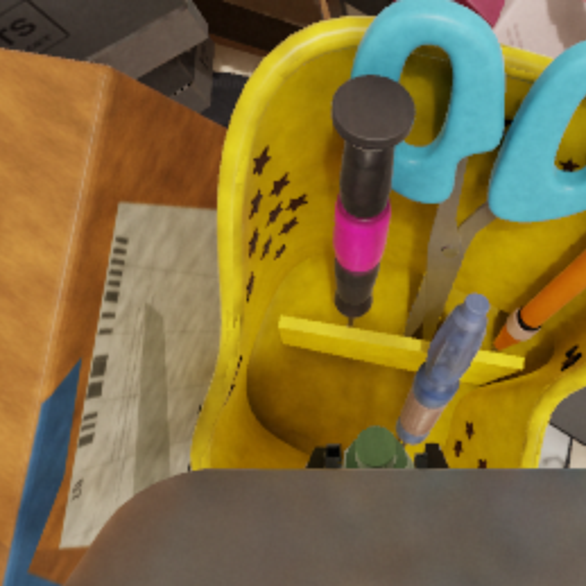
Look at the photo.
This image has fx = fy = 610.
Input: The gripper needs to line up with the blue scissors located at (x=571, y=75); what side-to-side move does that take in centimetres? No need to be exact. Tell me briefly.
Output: I'd say 4 centimetres to the right.
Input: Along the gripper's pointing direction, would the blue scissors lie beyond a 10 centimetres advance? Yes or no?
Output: No.
